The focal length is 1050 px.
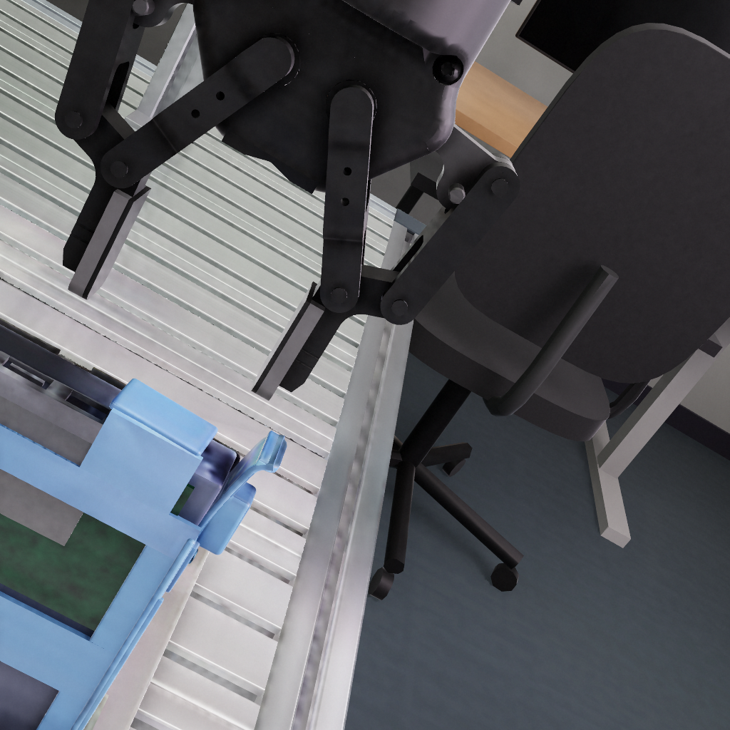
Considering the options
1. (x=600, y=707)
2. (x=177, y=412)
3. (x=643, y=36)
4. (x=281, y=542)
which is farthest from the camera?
(x=600, y=707)

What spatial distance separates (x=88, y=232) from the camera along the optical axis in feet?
1.075

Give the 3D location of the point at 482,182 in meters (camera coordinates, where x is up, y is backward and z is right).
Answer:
(0.054, -0.311, 0.035)

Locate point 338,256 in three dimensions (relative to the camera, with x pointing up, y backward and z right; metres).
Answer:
(0.033, -0.321, -0.008)

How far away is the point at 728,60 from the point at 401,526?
1008mm

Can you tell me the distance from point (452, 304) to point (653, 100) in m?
0.592

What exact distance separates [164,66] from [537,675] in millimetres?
1530

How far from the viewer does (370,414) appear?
71.2cm

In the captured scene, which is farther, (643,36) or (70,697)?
(643,36)

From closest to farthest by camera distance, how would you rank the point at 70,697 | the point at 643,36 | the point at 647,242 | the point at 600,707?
1. the point at 70,697
2. the point at 643,36
3. the point at 647,242
4. the point at 600,707

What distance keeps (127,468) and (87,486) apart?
0.013 metres

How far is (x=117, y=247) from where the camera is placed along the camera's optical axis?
337 mm

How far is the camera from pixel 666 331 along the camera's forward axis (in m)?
1.780

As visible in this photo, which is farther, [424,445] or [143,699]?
[424,445]

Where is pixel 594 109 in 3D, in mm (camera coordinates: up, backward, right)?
(382, -1572, 343)

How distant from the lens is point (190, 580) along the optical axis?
1.507ft

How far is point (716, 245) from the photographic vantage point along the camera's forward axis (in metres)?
1.678

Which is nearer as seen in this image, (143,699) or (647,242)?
(143,699)

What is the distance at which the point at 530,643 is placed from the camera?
212.2cm

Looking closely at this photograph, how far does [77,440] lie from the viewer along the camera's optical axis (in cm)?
26.2

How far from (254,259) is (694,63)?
98.3 cm

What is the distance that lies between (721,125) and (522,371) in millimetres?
567

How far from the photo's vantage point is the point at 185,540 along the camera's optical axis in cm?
27.1
